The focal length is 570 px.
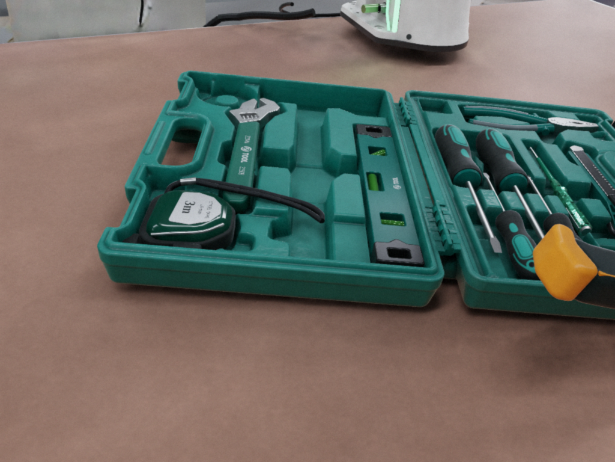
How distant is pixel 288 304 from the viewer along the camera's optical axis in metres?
0.425

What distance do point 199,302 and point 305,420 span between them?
0.124 metres

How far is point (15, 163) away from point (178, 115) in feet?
0.528

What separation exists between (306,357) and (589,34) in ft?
3.298

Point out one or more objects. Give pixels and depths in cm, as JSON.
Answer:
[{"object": "tape measure", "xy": [177, 222], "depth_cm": 42.1}]

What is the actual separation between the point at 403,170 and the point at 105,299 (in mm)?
279

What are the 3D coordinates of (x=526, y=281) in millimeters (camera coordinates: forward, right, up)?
(403, 154, -36)

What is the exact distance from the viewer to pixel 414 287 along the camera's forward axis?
40.3 cm

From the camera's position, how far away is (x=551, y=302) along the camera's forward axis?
41.4cm

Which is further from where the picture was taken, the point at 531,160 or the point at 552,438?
the point at 531,160

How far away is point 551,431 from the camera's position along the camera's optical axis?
35.4cm

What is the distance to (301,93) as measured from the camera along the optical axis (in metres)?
0.665

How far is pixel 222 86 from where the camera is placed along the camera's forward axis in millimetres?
662

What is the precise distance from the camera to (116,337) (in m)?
0.385

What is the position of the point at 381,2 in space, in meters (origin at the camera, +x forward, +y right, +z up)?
(0.879, 0.114, 0.351)

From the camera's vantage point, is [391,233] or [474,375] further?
[391,233]

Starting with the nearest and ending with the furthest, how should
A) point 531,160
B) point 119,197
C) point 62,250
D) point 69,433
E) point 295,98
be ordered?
point 69,433
point 62,250
point 119,197
point 531,160
point 295,98

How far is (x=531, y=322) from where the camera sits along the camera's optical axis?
43.3 cm
